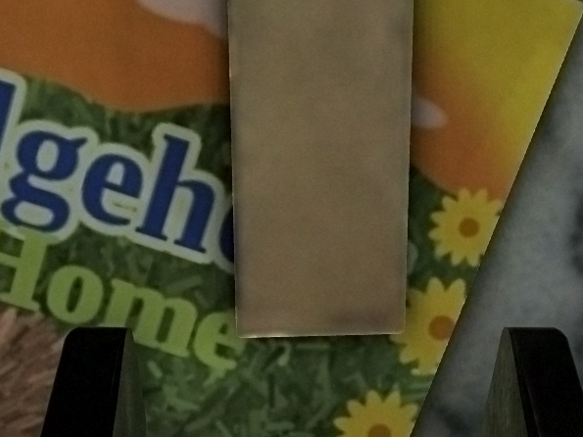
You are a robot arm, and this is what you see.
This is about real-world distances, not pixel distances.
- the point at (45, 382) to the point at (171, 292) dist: 2.6 centimetres
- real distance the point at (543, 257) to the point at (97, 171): 7.5 centimetres
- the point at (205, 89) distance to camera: 14.7 centimetres
